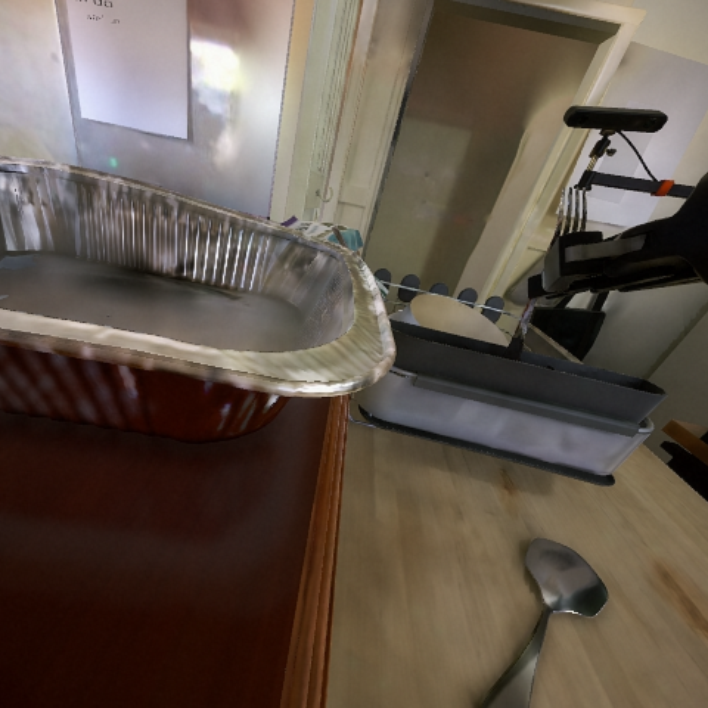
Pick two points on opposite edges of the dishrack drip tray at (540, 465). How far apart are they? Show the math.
Actual size ≈ 28.4 cm
Edges: (361, 414), (613, 483)
Size in the image = √((613 - 361)² + (483 - 414)²) = 261 px
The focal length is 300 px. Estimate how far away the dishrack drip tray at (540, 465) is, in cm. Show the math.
Distance from the camera = focal length × actual size / size in the image = 300 × 28.4 / 261 = 32.6 cm
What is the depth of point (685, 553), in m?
0.332
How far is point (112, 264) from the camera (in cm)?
28.6
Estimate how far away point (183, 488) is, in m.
0.115
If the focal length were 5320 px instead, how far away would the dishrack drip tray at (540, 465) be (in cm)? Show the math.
Distance from the camera = focal length × actual size / size in the image = 5320 × 28.4 / 261 = 578.9 cm
